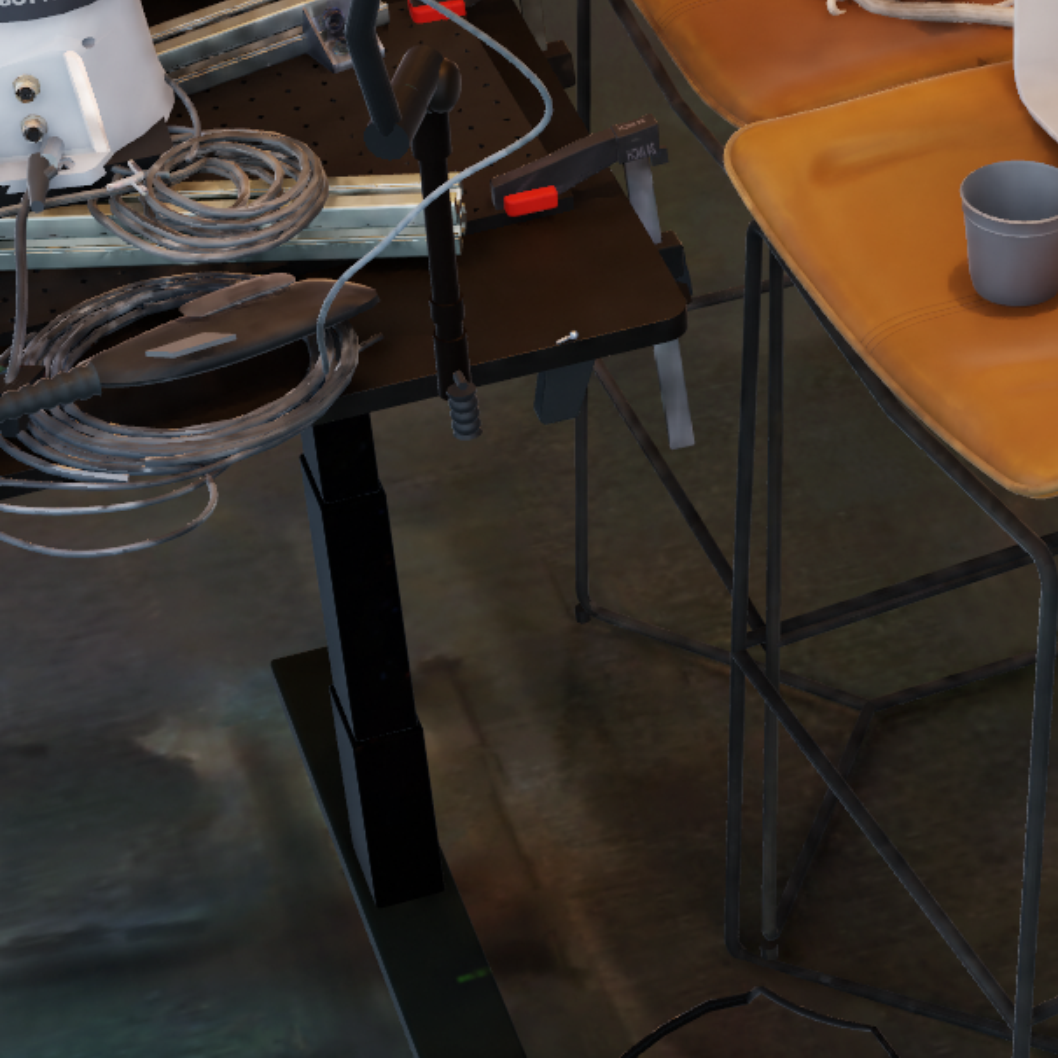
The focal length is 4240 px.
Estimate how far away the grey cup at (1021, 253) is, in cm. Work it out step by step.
True size ≈ 9.6 cm
Opposite edges: (1021, 161), (1021, 307)
Apparent size = 307 − 161 = 146 px
Distance from the camera = focal length × true size / apparent size = 4240 × 9.6 / 146 = 278.8 cm
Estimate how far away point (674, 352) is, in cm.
286.1
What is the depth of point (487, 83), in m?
2.895
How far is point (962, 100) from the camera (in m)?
2.854
